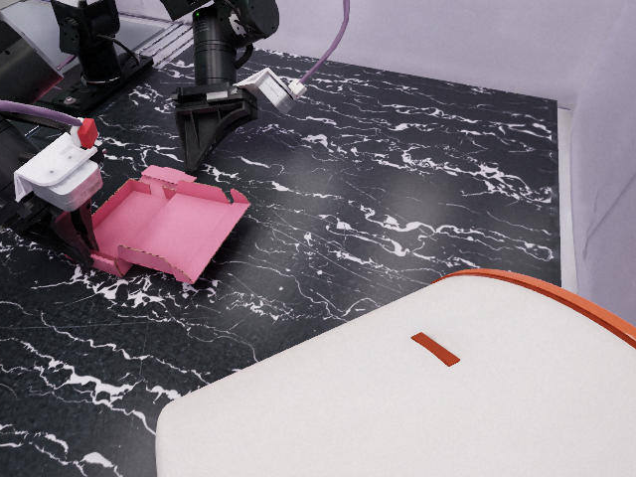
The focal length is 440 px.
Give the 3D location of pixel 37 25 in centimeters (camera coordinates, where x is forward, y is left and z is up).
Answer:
(93.9, 61.7, 46.8)

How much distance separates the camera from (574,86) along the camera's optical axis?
0.782 metres

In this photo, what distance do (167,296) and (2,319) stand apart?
0.168 metres

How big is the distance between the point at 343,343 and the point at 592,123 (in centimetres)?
60.7

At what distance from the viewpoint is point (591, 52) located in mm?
738

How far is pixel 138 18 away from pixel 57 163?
31.49 inches

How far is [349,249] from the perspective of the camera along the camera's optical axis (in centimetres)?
52.1

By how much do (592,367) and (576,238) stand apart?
466 mm

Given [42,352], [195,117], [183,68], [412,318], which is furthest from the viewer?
[183,68]

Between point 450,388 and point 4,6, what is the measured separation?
4.293 feet

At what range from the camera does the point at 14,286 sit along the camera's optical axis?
472 millimetres

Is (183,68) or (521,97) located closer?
(521,97)

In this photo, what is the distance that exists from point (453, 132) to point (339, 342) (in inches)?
22.72

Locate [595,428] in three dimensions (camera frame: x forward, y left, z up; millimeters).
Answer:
(137, -85, -58)

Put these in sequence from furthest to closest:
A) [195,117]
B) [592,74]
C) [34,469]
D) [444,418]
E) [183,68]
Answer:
[183,68]
[592,74]
[195,117]
[34,469]
[444,418]

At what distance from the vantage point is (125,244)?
0.514m

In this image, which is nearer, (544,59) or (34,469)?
(34,469)

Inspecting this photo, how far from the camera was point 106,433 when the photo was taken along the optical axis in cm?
37.2

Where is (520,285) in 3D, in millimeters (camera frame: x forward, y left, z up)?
(197, -90, -21)

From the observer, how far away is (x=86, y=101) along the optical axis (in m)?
0.705

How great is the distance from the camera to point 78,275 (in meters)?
0.484

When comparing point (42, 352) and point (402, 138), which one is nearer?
point (42, 352)

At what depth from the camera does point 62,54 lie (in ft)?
2.784
